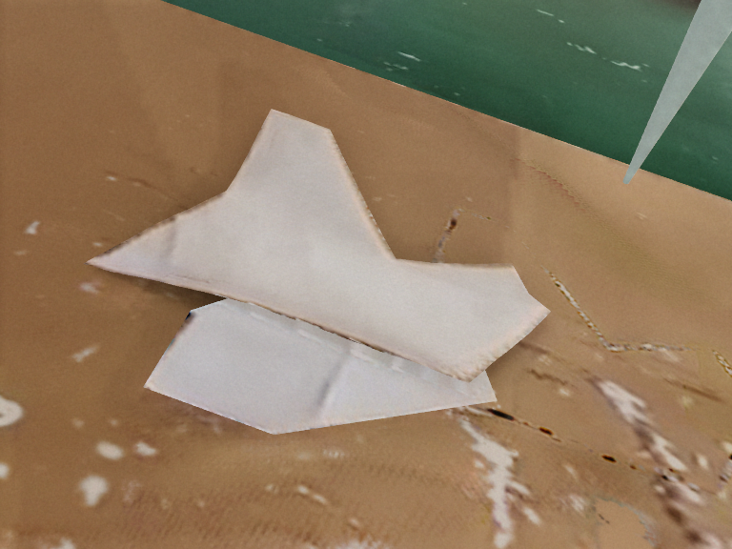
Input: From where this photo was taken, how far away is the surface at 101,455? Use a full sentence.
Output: The surface at 101,455 has a depth from the camera of 17.6 centimeters.
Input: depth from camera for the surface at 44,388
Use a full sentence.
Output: The camera is separated from the surface at 44,388 by 18.5 centimeters.
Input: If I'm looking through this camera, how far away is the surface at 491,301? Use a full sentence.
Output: Seen from the camera, the surface at 491,301 lies at a depth of 25.2 centimeters.
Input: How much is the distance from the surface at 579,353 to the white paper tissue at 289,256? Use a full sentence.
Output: A string stretched from the surface at 579,353 to the white paper tissue at 289,256 would measure 8.3 centimeters.
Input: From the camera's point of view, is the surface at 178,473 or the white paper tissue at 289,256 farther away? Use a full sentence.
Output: When the white paper tissue at 289,256 and the surface at 178,473 are compared by camera distance, the farther is the white paper tissue at 289,256.
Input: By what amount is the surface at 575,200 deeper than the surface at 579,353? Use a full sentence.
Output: The camera's distance to the surface at 575,200 is greater than its distance to the surface at 579,353 by 7.5 centimeters.
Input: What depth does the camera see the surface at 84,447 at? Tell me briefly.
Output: The depth of the surface at 84,447 is 17.6 centimeters.
